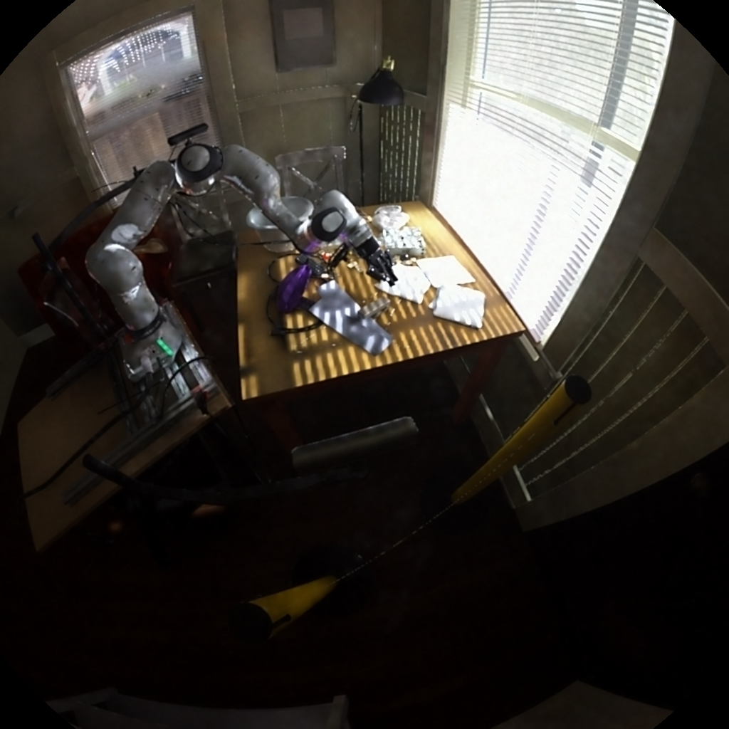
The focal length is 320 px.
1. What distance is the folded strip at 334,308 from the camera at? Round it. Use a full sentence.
The distance from the camera to the folded strip at 334,308 is 100 centimetres.
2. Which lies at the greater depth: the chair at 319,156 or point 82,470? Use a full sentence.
Of the pair the chair at 319,156 and point 82,470, the one farther out is the chair at 319,156.
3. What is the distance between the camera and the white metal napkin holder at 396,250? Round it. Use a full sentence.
The camera sees the white metal napkin holder at 396,250 at a depth of 116 centimetres.
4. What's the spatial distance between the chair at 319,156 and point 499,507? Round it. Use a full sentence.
The distance from the chair at 319,156 to point 499,507 is 212 centimetres.
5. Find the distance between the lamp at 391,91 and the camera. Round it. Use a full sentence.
From where the picture was taken, the lamp at 391,91 is about 104 centimetres away.
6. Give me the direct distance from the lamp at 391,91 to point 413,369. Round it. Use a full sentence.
The lamp at 391,91 and point 413,369 are 143 centimetres apart.
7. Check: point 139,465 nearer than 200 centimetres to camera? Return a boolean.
True
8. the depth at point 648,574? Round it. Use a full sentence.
Point 648,574 sits 52 centimetres from the camera.
